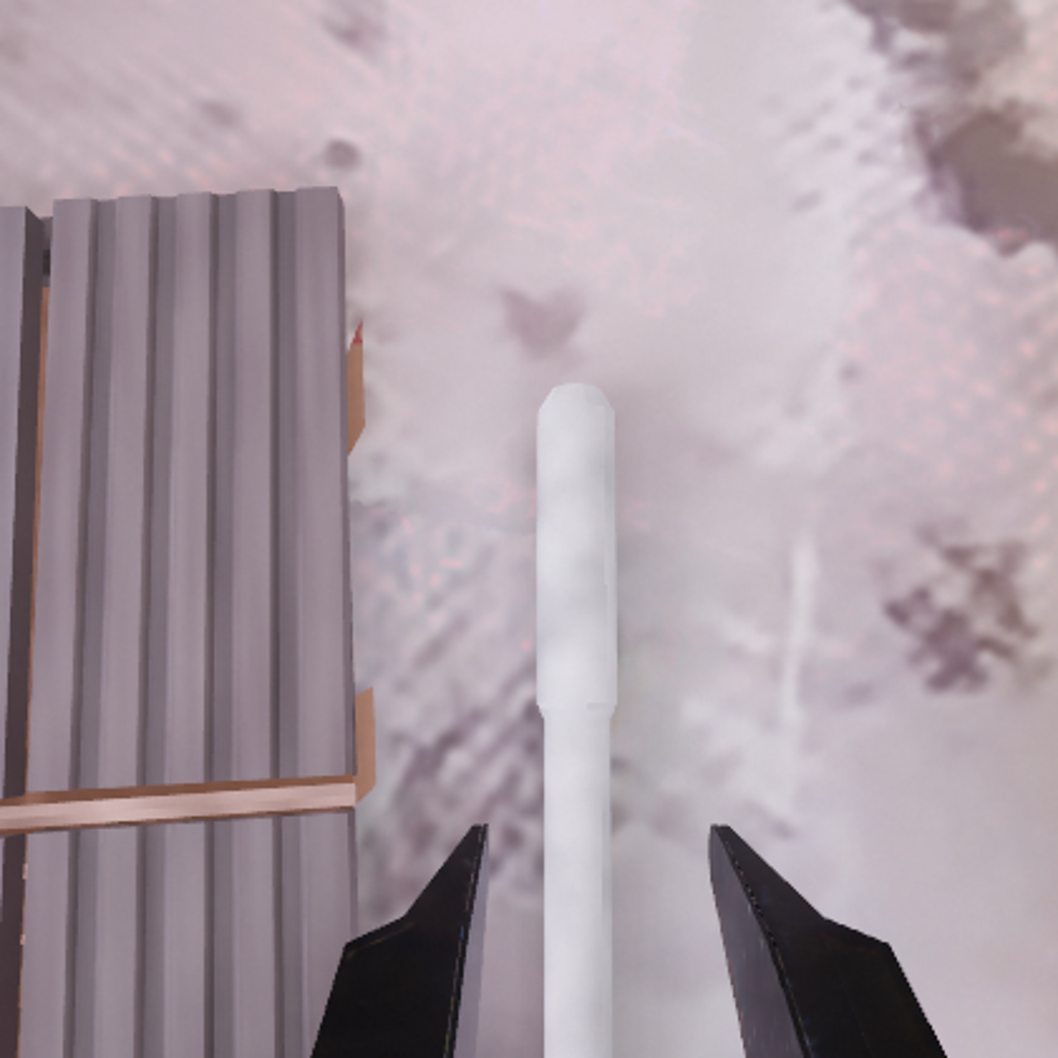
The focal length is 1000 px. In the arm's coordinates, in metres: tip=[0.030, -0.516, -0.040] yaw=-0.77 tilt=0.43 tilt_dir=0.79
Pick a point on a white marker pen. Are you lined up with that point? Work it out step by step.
White marker pen: at (565, 812)
Going straight down, the gripper lands at: (593, 827)
Error right in the image ~ -0.004 m
Error up in the image ~ 0.003 m
Image right, in the arm's axes = (cos(yaw), sin(yaw)) = (cos(-0.77), sin(-0.77)) = (0.718, -0.696)
Image up, in the arm's axes = (-sin(yaw), cos(yaw)) = (0.696, 0.718)
Move = error right * image right + error up * image up = -0.004 * (0.718, -0.696) + 0.003 * (0.696, 0.718) = (-0.001, 0.005) m
Target = tip + move = (0.030, -0.516) + (-0.001, 0.005) = (0.029, -0.511) m
Distance to move = sqrt((-0.001)**2 + 0.005**2) = 0.005 m
Lined up (within 0.02 m)? 0.005 < 0.02, so yes
